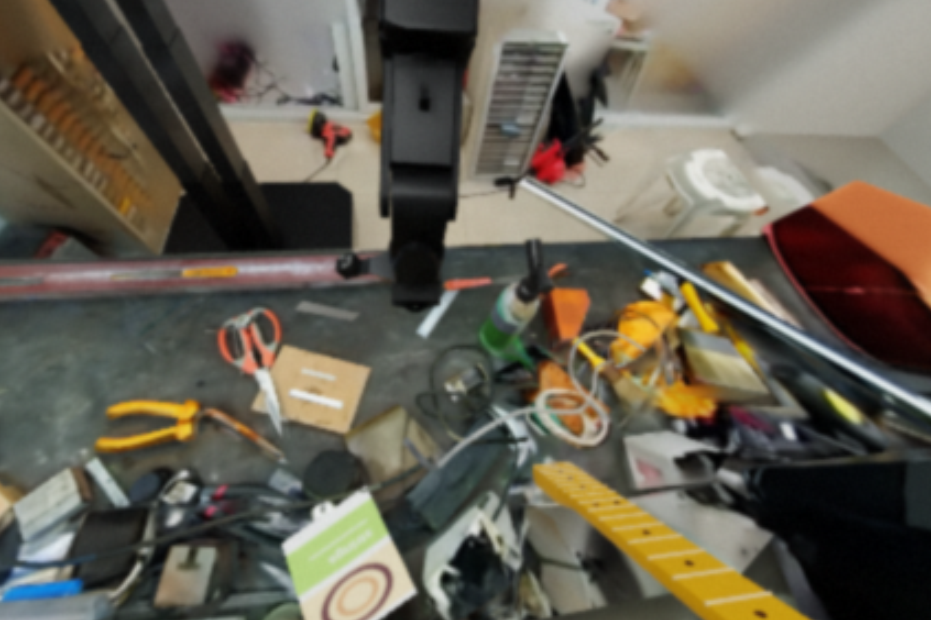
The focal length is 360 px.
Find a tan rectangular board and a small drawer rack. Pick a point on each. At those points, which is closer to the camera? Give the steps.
Tan rectangular board: pixel (302, 359), depth ≈ 56.9 cm
Small drawer rack: pixel (516, 97), depth ≈ 146.4 cm
Comparison: 56.9 < 146.4
Answer: tan rectangular board
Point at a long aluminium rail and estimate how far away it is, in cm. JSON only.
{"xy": [903, 399], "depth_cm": 57.9}
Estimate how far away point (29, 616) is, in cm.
37.2
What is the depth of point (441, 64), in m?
0.337
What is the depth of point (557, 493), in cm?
43.6
